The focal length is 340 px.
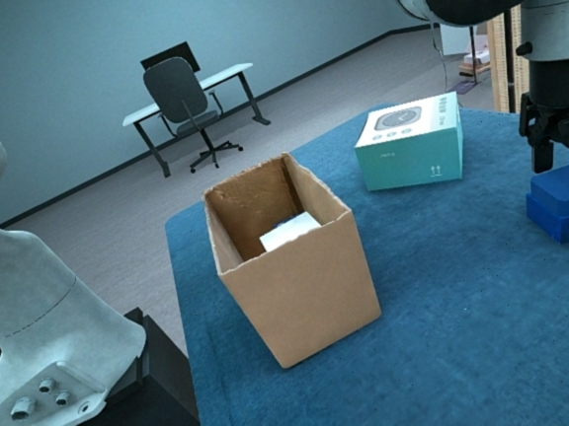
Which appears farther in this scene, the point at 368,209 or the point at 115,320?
the point at 368,209

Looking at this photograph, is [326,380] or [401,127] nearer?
[326,380]

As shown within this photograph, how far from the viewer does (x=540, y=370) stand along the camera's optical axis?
29.2cm

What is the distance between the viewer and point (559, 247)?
0.383m

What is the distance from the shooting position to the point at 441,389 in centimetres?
31.3

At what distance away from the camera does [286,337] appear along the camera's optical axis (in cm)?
37.5

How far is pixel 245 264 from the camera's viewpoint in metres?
0.324

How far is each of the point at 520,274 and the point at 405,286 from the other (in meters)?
0.129

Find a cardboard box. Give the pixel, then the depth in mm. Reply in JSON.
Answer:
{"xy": [315, 270], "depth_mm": 346}

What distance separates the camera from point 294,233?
1.598 feet

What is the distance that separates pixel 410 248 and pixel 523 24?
0.290 m

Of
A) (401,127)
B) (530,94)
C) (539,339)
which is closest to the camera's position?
(539,339)

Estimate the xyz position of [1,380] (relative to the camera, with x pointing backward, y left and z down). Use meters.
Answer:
(-0.444, 0.356, 0.212)

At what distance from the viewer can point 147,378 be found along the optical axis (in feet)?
1.607

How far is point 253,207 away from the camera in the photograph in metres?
0.558

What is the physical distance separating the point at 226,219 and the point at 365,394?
326mm

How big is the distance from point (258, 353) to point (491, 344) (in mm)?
268

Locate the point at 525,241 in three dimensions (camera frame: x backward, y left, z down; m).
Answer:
(-0.410, -0.304, 0.036)
